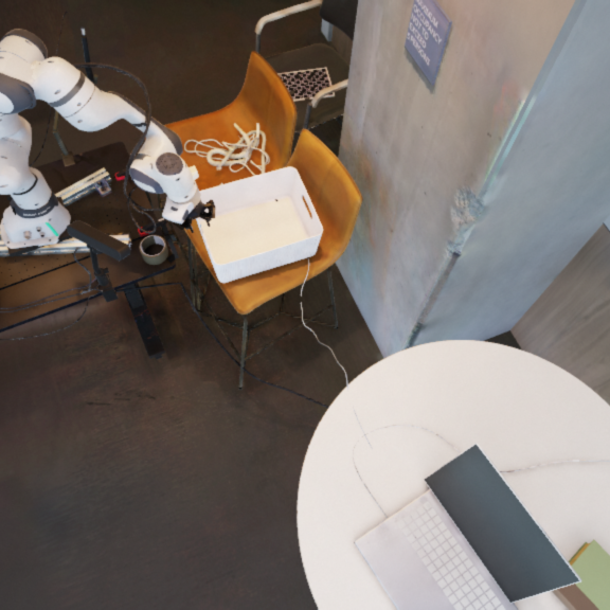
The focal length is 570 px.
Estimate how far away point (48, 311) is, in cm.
181.8
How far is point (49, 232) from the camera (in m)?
1.846
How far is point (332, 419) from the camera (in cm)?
140.4
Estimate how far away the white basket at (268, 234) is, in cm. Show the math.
Physical span ≈ 40.7 cm
Edge pixels: (203, 239), (313, 206)
Span in pixels = √((313 - 203)² + (239 - 206)²) = 115 px
Distance from the camera = focal length × physical span / span in pixels = 570 × 40.7 / 115 = 201.7 cm
